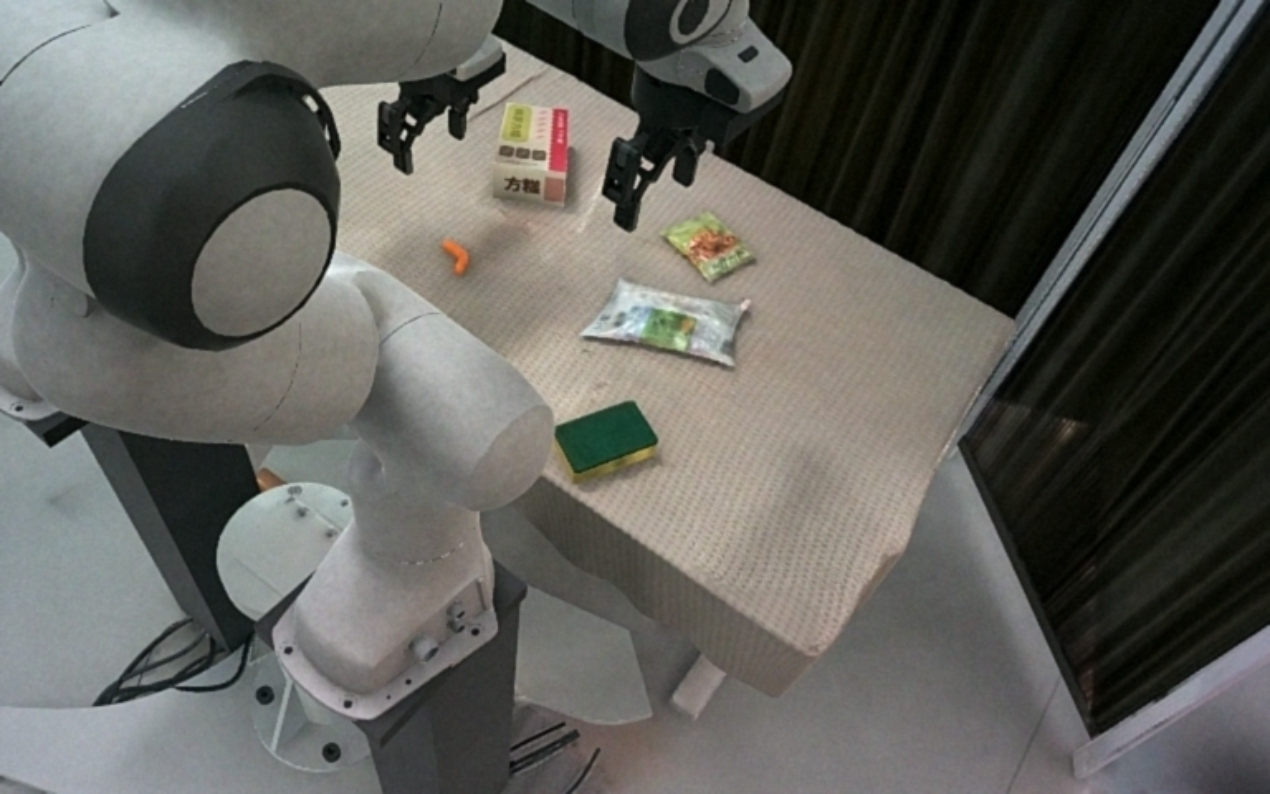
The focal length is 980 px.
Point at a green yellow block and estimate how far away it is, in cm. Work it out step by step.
Pixel: (617, 449)
Endpoints: (559, 457), (649, 423)
Span in pixels = sqrt((649 - 559)**2 + (457 - 423)**2) = 96 px
Real span ~ 11.2 cm
Distance from the camera = focal length * real span / span in pixels = 980 * 11.2 / 96 = 114.3 cm
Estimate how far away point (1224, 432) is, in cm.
138.4
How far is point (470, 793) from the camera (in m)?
1.41
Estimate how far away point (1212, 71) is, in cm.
135.6
